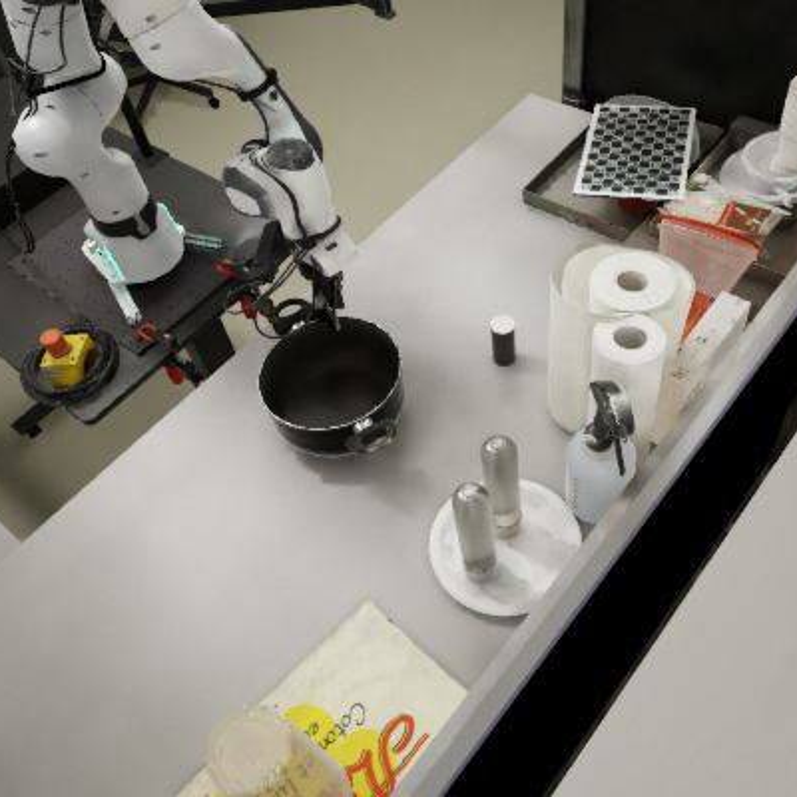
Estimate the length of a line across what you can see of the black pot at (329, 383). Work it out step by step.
True size ≈ 25.1 cm
Edge pixels: (257, 379), (404, 393)
Apparent size = √((404 - 257)² + (393 - 379)²) = 148 px
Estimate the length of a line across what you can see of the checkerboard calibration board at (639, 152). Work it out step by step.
True size ≈ 19.9 cm
Edge pixels: (584, 149), (689, 155)
Apparent size = √((689 - 584)² + (155 - 149)²) = 105 px
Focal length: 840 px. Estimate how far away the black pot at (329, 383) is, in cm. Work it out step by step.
Depth = focal length · true size / apparent size = 840 · 25.1 / 148 = 142.5 cm
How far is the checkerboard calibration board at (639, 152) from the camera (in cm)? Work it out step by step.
Depth = focal length · true size / apparent size = 840 · 19.9 / 105 = 159.2 cm
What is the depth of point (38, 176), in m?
1.876
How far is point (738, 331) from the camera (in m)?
1.343
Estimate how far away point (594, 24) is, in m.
1.765
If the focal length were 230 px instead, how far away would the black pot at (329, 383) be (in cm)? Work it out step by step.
Depth = focal length · true size / apparent size = 230 · 25.1 / 148 = 39.0 cm
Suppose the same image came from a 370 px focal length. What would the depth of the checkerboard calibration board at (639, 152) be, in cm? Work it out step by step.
Depth = focal length · true size / apparent size = 370 · 19.9 / 105 = 70.1 cm
